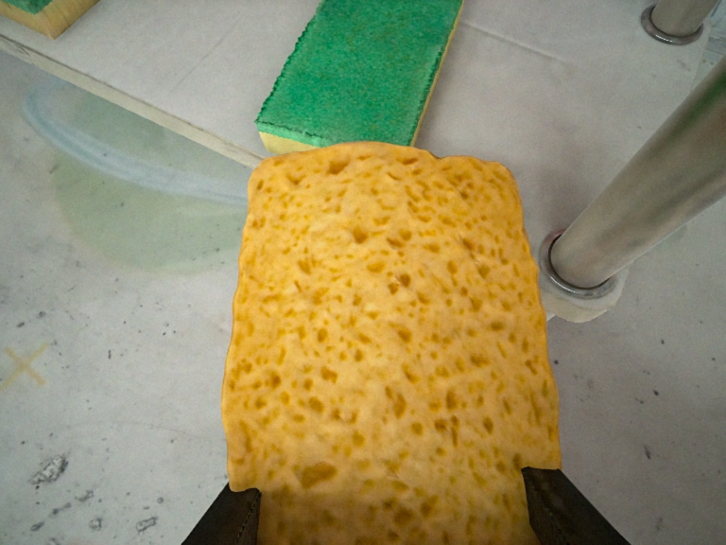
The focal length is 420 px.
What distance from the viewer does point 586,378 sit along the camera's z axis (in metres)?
0.224

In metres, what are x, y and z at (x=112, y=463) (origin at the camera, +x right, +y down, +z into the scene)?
(-0.126, 0.096, 0.213)

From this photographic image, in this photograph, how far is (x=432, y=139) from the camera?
0.667 ft

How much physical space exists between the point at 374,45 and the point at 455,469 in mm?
186

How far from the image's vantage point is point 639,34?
22.7 centimetres

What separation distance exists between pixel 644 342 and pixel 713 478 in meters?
0.069

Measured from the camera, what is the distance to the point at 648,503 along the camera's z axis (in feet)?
0.661

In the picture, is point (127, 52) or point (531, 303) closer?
point (531, 303)

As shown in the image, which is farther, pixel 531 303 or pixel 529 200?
pixel 529 200

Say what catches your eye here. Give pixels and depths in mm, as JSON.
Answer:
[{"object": "orange cleaning sponge", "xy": [375, 431], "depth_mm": 82}]

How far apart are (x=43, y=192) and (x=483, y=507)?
0.318m

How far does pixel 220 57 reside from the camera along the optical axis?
0.226 metres

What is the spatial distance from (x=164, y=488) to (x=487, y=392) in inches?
7.60

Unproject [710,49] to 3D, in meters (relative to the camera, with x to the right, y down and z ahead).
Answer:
(0.273, -0.175, 0.331)

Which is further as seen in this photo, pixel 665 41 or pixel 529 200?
pixel 665 41

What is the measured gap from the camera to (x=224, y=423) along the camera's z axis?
0.269 feet

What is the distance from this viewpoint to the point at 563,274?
0.170m

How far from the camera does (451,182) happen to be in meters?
0.095
